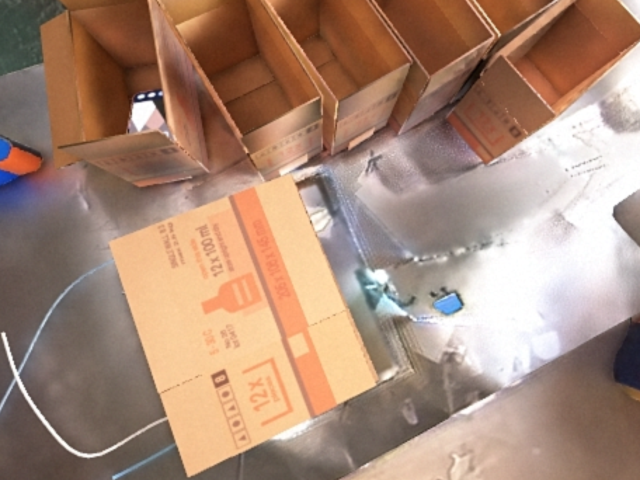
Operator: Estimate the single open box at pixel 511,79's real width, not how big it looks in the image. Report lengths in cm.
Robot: 11.7cm
